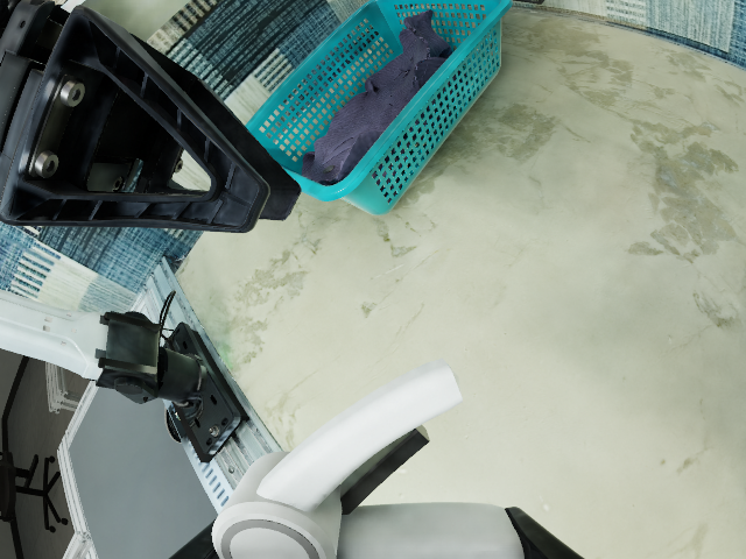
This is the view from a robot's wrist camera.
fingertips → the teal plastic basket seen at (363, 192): 32.5 cm
